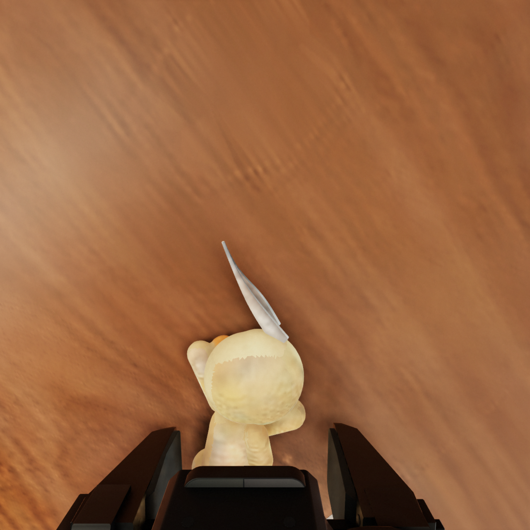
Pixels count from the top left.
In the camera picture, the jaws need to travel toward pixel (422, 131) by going up.
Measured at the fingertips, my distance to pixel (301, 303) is 2.2 in.
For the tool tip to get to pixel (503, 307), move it 3.7 in to the right, 2.0 in up and 0.4 in forward.
